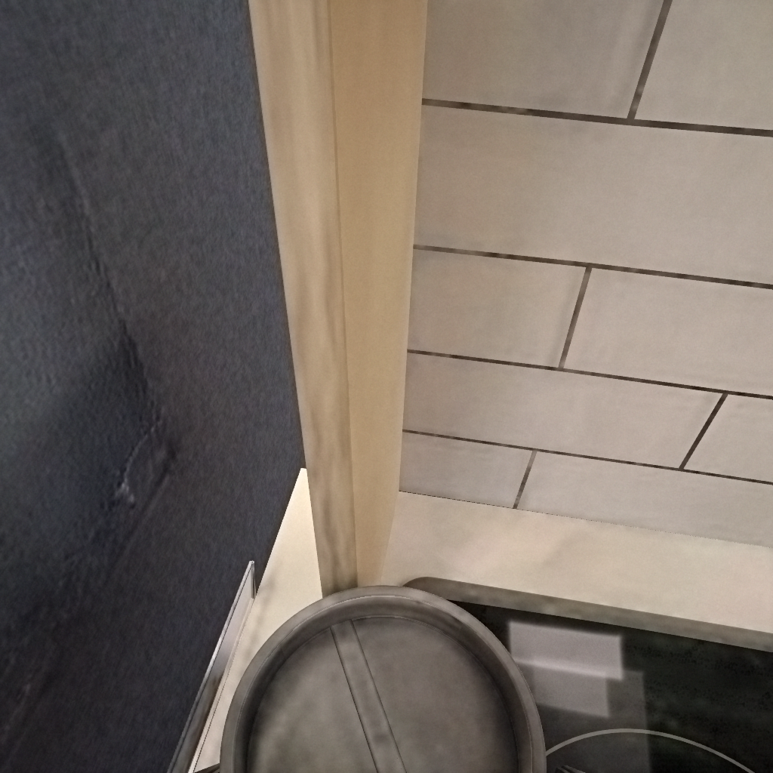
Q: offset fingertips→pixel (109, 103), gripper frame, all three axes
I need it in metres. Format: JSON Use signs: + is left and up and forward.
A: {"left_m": 0.162, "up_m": 0.184, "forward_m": 0.267}
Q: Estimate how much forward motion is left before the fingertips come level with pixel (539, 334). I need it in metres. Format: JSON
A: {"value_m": 0.067}
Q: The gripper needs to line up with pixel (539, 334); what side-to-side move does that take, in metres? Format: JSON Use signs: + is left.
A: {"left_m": -0.043}
